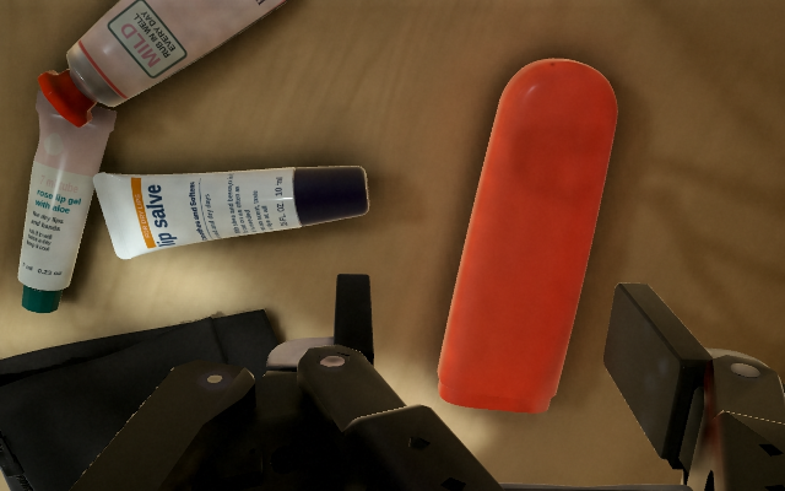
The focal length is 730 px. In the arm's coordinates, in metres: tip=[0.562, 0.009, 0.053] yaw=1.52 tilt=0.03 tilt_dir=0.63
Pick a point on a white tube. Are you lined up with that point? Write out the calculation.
White tube: pixel (189, 217)
Where the gripper would land: (444, 202)
Gap right in the image ≈ -0.080 m
Gap up in the image ≈ -0.002 m
Image right, in the arm's axes = (cos(yaw), sin(yaw)) = (cos(1.52), sin(1.52)) = (0.051, 0.999)
Image up, in the arm's axes = (-sin(yaw), cos(yaw)) = (-0.999, 0.051)
Move = gap right × image right + gap up × image up = -0.080 × (0.051, 0.999) + (-0.002) × (-0.999, 0.051) = (-0.002, -0.080) m
Target = tip + move = (0.562, 0.009) + (-0.002, -0.080) = (0.560, -0.071) m
Length of the move = √((-0.002)² + (-0.080)²) = 0.080 m
Lined up (within 0.02 m)? 0.080 ≥ 0.02, so no
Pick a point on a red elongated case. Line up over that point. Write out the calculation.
Red elongated case: pixel (514, 344)
Where the gripper would land: (444, 202)
Gap right in the image ≈ 0.024 m
Gap up in the image ≈ -0.042 m
Image right, in the arm's axes = (cos(yaw), sin(yaw)) = (cos(1.52), sin(1.52)) = (0.051, 0.999)
Image up, in the arm's axes = (-sin(yaw), cos(yaw)) = (-0.999, 0.051)
Move = gap right × image right + gap up × image up = 0.024 × (0.051, 0.999) + (-0.042) × (-0.999, 0.051) = (0.043, 0.022) m
Target = tip + move = (0.562, 0.009) + (0.043, 0.022) = (0.605, 0.031) m
Length of the move = √(0.043² + 0.022²) = 0.048 m
Lined up to begin with (within 0.02 m)? 0.048 ≥ 0.02, so no
